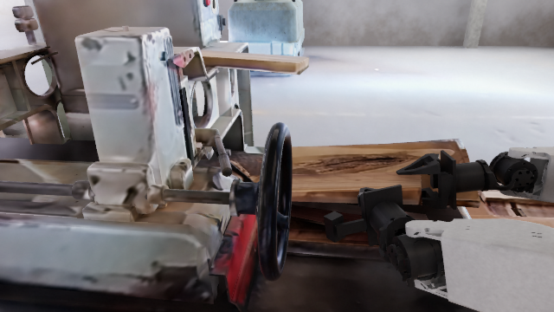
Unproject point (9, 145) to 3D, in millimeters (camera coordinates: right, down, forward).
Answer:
(-881, -36, 1216)

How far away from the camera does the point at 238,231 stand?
1.985 feet

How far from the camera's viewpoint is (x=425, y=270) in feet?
1.62

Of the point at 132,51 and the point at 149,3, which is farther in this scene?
the point at 149,3

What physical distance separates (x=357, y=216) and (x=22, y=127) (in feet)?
4.17

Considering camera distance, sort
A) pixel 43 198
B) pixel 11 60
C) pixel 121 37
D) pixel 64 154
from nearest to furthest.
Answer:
pixel 121 37 < pixel 43 198 < pixel 11 60 < pixel 64 154

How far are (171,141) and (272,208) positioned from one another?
0.850ft

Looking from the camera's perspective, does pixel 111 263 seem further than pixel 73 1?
No

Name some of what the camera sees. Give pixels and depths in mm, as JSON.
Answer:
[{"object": "plank", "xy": [254, 62], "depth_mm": 781}]

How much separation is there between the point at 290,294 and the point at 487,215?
80.7cm

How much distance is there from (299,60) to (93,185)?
45.7 centimetres

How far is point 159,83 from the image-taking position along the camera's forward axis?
556 millimetres

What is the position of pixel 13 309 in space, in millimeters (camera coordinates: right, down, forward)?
(-434, 253, 609)

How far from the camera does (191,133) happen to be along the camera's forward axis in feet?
2.30

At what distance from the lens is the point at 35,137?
1.21 metres

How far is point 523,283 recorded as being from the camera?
0.40 metres

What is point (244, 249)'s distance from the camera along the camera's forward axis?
628mm

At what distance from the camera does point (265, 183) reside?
0.43 meters
